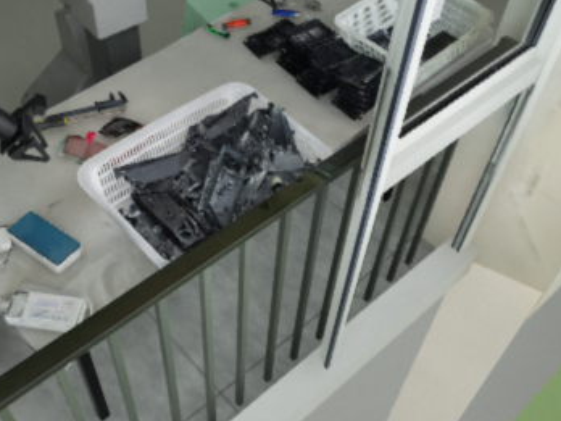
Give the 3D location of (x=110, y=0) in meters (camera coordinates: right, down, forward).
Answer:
(-0.457, -0.564, 1.842)

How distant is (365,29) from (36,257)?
1135 millimetres

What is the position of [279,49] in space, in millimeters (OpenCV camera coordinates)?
(-3, -461, 1973)

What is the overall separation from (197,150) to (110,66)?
1.841 ft

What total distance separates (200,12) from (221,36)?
57.1 centimetres

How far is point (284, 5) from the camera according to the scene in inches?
83.35

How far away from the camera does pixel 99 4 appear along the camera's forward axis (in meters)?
1.824

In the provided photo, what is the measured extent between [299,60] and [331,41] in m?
0.100

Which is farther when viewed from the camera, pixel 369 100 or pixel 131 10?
pixel 131 10

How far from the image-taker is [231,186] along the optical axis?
144.4 cm

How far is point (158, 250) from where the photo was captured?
4.559 ft

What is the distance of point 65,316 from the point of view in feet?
4.514

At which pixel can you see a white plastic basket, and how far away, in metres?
[241,91], 1.683 metres

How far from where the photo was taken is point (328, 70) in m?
1.838

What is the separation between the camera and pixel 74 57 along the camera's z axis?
88.53 inches

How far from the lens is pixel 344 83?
1781 millimetres

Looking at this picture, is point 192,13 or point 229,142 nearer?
point 229,142

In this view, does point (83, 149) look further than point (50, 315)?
Yes
